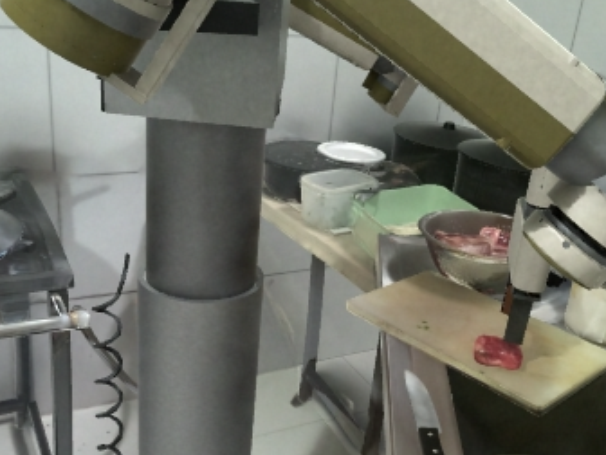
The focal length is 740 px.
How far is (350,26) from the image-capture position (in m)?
0.43

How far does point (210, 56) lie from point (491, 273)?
0.72 m

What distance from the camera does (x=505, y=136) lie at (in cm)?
43.9

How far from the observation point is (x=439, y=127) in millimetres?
2180

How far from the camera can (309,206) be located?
1.80 metres

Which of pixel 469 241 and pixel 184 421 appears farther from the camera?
pixel 469 241

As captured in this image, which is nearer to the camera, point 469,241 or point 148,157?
point 148,157

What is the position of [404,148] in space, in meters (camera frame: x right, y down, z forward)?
(0.291, -0.222, 2.111)

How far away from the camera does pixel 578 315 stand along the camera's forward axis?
1181 millimetres

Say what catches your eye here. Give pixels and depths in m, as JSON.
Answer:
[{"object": "translucent plastic container", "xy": [332, 183], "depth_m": 1.779}, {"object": "cream cutting board", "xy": [412, 318], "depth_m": 1.174}]

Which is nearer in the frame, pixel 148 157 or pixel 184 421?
pixel 148 157

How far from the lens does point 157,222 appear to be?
856 millimetres

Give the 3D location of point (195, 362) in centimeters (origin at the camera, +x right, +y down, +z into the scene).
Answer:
(-12.9, 16.2, 89.2)

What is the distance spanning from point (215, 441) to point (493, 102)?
0.66 meters

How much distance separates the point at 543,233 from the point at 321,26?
0.79 metres

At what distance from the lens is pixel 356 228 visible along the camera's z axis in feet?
5.71

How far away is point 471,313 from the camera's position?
1.21 metres

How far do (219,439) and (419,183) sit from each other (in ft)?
3.98
